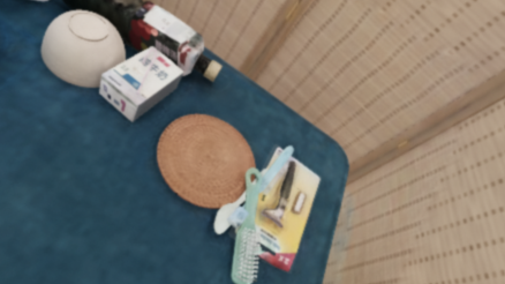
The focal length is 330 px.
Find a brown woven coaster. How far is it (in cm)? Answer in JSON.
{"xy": [197, 157], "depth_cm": 47.6}
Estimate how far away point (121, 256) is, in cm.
37.4
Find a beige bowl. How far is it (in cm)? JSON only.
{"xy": [90, 39], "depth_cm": 43.0}
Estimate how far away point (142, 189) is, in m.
0.42
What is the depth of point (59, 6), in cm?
51.2
